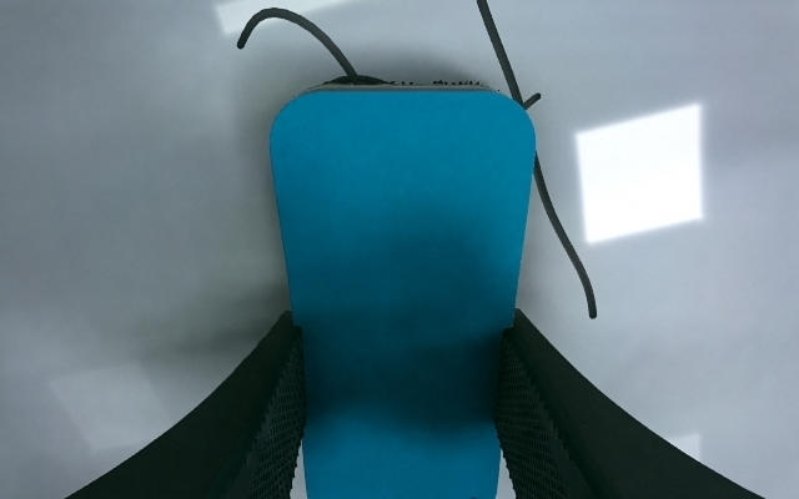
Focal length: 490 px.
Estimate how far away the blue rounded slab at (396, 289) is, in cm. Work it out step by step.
Real size ≈ 4.7 cm
Edges: (289, 289), (516, 289)
Apparent size = 516 - 289 = 227 px
Distance from the camera = focal length · real size / apparent size = 490 · 4.7 / 227 = 10.1 cm
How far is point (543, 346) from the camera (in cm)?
9.7
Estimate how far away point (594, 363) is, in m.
0.138
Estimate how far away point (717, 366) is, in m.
0.138
